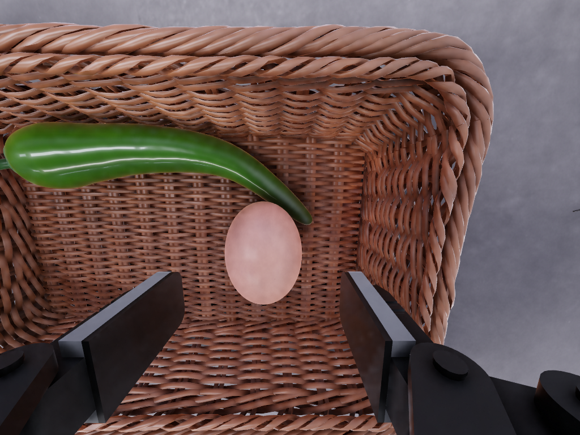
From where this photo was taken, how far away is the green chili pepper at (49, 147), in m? 0.098 metres, roughly.
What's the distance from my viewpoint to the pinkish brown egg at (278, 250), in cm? Maybe 10.1 centimetres.
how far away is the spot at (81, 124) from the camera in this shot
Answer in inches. I'd estimate 4.2 inches.
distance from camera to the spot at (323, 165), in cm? I'd say 13.5 centimetres.
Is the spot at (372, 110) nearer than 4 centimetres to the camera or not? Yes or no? no
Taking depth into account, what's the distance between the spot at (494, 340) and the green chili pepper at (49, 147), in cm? I'd say 32.5 centimetres.
